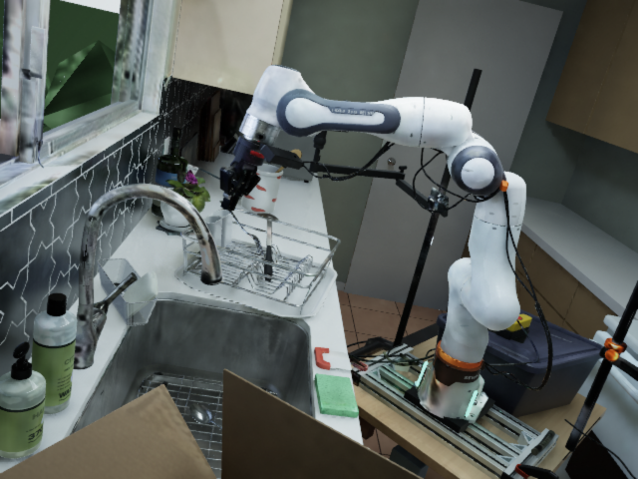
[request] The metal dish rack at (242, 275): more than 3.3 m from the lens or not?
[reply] no
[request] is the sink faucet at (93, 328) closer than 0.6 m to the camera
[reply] no
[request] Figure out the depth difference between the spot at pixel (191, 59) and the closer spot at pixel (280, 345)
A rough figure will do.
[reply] 0.4 m, approximately.
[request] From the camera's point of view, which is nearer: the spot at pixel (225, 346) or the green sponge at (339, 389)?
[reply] Should be the green sponge at (339, 389).
